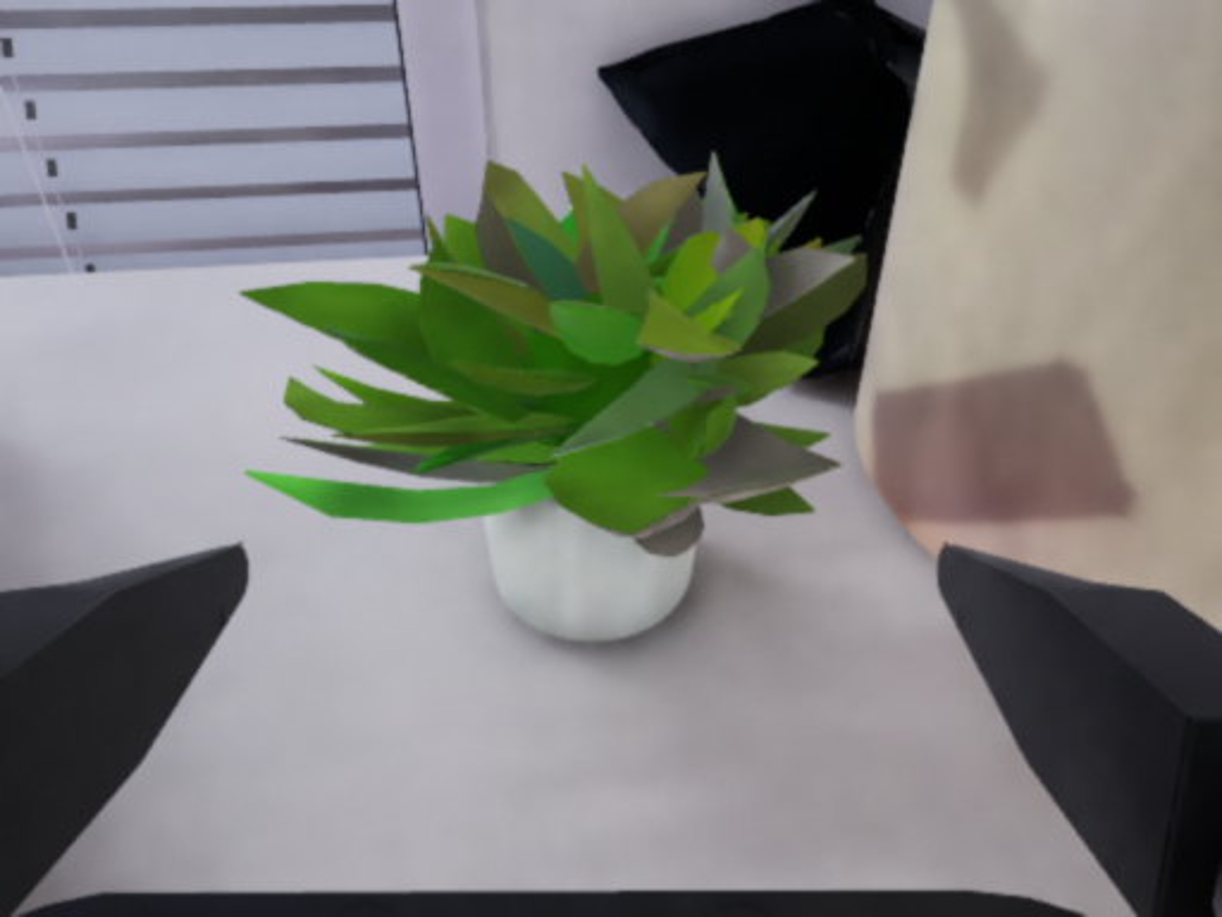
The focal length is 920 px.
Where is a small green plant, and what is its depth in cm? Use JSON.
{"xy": [652, 361], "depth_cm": 17.1}
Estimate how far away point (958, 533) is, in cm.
22.5
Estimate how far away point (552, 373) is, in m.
0.170
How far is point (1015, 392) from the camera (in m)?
0.196
